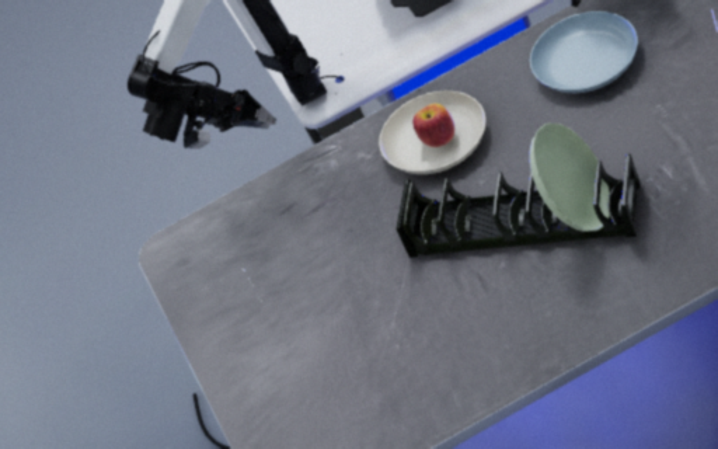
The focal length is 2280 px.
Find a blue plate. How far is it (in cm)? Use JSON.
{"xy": [563, 56], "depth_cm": 409.4}
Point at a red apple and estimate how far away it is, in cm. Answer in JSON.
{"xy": [435, 121], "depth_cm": 399.0}
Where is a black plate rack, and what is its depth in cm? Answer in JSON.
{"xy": [470, 223], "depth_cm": 388.2}
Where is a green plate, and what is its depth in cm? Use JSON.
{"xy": [551, 145], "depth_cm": 378.9}
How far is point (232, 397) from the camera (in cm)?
379.6
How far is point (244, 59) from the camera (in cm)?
557.5
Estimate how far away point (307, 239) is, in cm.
399.2
